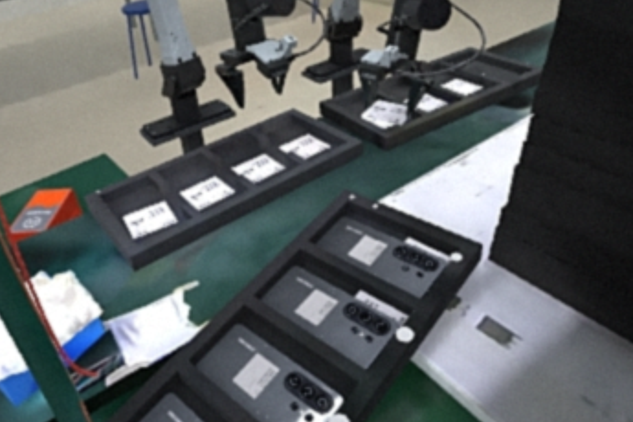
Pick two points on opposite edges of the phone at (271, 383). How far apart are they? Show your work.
Actual size ~ 7.4 cm
Edges: (248, 412), (291, 361)
Size in pixels = sqrt((291 - 248)**2 + (412 - 361)**2) = 67 px
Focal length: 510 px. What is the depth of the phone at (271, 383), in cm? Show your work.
Distance from the camera = focal length * actual size / size in pixels = 510 * 7.4 / 67 = 56.3 cm
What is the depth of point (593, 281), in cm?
59.2
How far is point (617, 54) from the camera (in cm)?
51.0
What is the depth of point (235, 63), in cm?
87.4
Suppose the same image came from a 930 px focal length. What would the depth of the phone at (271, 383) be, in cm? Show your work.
Distance from the camera = focal length * actual size / size in pixels = 930 * 7.4 / 67 = 102.7 cm
